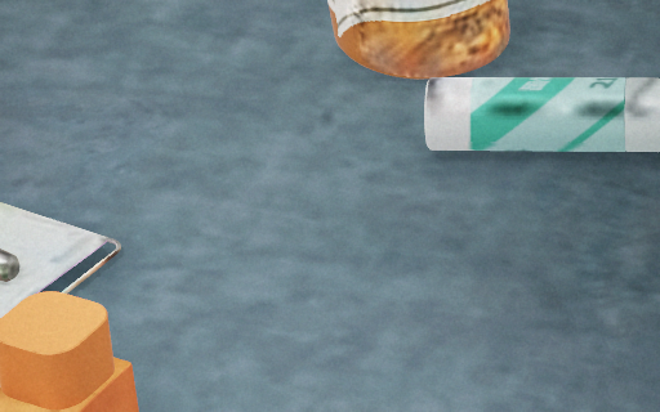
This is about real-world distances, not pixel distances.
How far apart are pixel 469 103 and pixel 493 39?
0.074m

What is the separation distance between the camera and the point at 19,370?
0.727 m

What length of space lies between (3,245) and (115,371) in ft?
0.444

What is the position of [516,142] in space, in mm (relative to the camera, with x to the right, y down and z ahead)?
(65, -22, 896)

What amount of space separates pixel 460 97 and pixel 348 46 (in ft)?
0.272

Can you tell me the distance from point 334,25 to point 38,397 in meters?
0.286

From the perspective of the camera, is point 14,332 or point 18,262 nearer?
point 14,332

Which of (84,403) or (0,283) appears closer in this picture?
(84,403)

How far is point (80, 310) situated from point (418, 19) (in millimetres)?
252

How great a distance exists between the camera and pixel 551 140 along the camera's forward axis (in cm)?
89.3

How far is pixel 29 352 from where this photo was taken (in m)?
0.722

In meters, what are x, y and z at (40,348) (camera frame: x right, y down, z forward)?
(-0.081, 0.040, 0.722)

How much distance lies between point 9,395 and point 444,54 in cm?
27.7

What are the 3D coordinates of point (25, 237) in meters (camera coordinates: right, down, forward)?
(-0.103, 0.011, 0.868)

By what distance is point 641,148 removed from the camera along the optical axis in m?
0.892

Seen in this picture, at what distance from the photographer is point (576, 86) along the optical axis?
0.892 meters

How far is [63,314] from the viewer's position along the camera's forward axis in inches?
28.96

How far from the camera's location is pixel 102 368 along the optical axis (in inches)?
28.96

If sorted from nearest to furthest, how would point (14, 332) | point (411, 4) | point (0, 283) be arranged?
point (14, 332)
point (0, 283)
point (411, 4)

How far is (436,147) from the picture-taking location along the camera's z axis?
2.965 ft

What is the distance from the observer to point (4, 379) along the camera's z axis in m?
0.733

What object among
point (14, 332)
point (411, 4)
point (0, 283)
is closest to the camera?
point (14, 332)

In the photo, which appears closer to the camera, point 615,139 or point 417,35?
point 615,139
